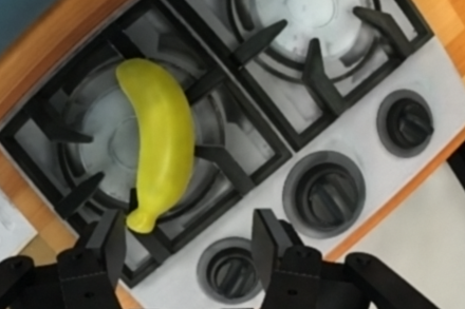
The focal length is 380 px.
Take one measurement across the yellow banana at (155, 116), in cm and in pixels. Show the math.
True size ≈ 7.9 cm
Opposite edges: (152, 62), (162, 212)
Size in the image = sqrt((162 - 152)^2 + (212 - 62)^2) = 150 px
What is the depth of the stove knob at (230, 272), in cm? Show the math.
True size ≈ 3.4 cm
Opposite edges: (223, 249), (239, 297)
Size in the image = sqrt((239 - 223)^2 + (297 - 249)^2) = 51 px
Depth = focal length * true size / size in the image = 380 * 3.4 / 51 = 25.3 cm
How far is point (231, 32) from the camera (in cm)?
21.8
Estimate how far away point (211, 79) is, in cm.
20.5
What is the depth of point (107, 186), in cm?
22.7
